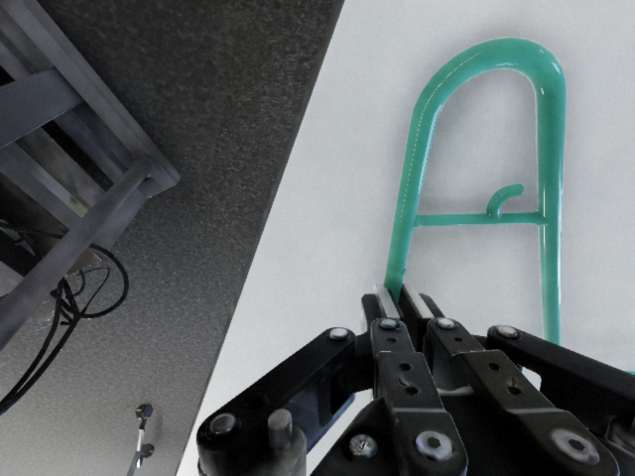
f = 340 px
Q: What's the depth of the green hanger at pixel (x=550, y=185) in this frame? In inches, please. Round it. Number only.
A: 5
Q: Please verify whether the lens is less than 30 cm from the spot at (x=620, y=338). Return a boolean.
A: true
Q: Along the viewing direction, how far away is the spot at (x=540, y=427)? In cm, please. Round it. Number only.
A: 7
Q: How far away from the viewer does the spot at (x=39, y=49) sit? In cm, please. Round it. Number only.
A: 71
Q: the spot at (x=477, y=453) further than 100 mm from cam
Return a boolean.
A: false
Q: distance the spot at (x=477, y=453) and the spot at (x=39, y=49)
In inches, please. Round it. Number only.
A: 39
